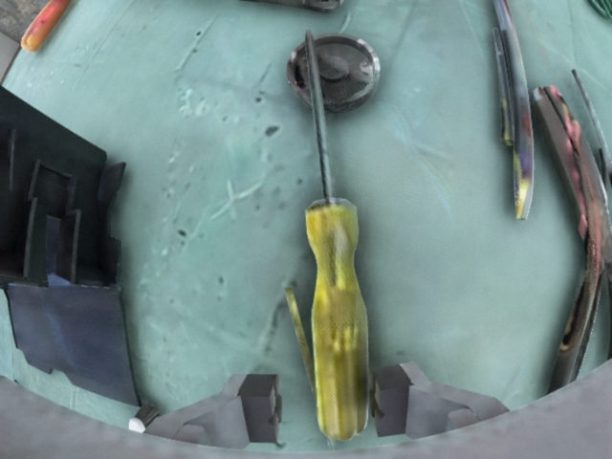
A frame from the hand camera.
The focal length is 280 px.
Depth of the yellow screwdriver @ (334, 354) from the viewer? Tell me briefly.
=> 80 mm or so.
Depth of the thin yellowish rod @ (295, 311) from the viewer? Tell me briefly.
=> 97 mm or so.
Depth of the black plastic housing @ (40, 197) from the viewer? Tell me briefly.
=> 80 mm or so.
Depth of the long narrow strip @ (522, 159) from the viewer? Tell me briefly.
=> 84 mm or so.
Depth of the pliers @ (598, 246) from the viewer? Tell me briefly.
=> 72 mm or so.
